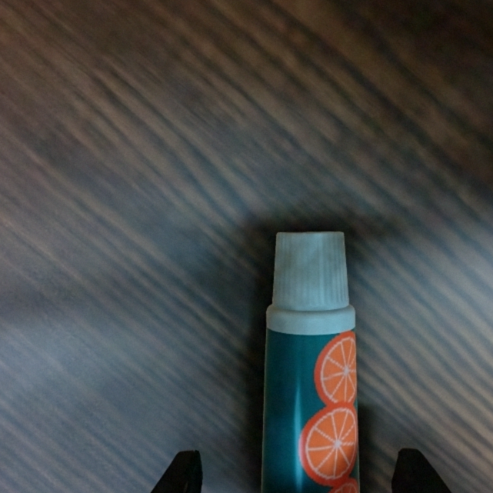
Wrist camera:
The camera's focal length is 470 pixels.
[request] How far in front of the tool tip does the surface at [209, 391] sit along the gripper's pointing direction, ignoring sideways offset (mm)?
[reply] 22 mm
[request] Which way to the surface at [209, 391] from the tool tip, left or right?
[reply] left
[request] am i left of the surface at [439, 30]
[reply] yes
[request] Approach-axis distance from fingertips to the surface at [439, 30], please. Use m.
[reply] 0.066 m
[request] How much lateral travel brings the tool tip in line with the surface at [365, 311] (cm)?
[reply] right 1.7 cm
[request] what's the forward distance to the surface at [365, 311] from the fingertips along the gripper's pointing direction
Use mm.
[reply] 32 mm
